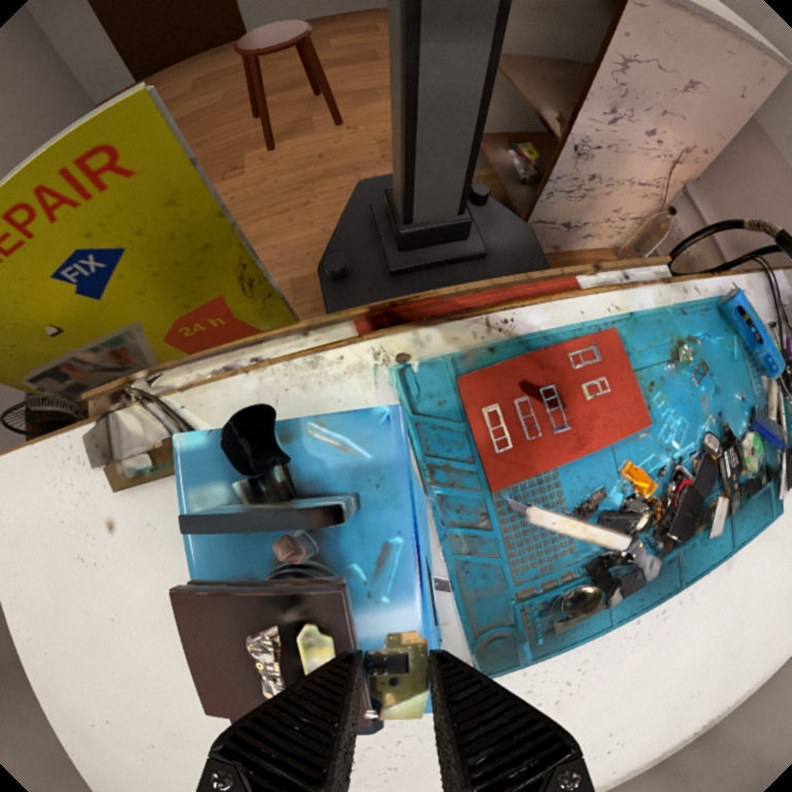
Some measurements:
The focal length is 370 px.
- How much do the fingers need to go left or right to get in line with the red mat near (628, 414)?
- My estimate is 21.7 cm to the right.
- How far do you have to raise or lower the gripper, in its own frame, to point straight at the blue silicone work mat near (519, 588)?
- In the end effector's frame, the vertical correction needed to align with the blue silicone work mat near (519, 588) is 11.8 cm down.
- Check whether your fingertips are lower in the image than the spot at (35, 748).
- No.
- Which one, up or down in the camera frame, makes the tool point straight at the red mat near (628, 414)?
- Go up to aim at the red mat near (628, 414).
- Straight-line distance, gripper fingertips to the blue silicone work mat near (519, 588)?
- About 23.1 cm.
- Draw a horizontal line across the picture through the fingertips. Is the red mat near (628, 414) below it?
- No.
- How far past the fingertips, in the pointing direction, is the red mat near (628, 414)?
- Estimated 21.6 cm.
